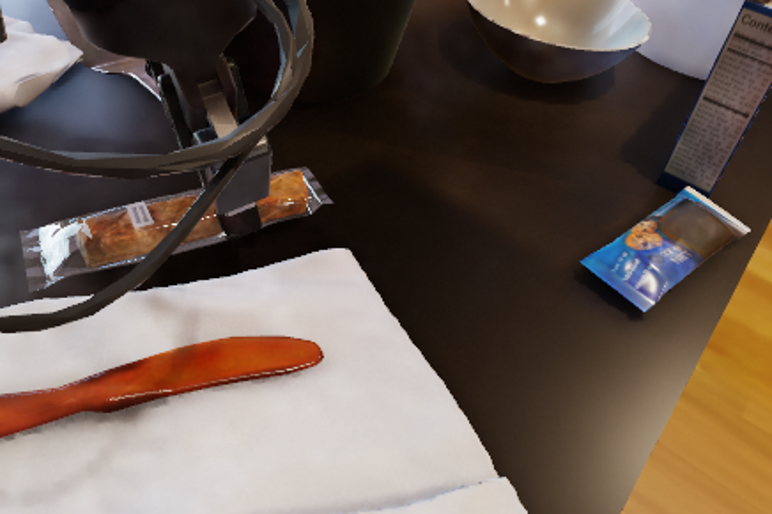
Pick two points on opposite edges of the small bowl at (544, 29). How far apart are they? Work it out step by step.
Actual size ≈ 14.0 cm
Opposite edges: (469, 7), (637, 49)
Size in pixels = √((637 − 469)² + (49 − 7)²) = 173 px
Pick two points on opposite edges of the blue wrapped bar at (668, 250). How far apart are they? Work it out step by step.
Actual size ≈ 4.4 cm
Opposite edges: (644, 219), (687, 274)
Size in pixels = √((687 − 644)² + (274 − 219)²) = 70 px
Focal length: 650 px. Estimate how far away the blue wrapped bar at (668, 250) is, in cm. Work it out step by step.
Distance = focal length × actual size ÷ size in pixels = 650 × 4.4 ÷ 70 = 40.9 cm
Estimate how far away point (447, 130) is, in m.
0.501
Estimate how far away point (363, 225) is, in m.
0.404
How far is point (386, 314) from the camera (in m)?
0.327
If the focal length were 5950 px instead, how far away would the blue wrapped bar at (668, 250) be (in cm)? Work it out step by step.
Distance = focal length × actual size ÷ size in pixels = 5950 × 4.4 ÷ 70 = 374.0 cm
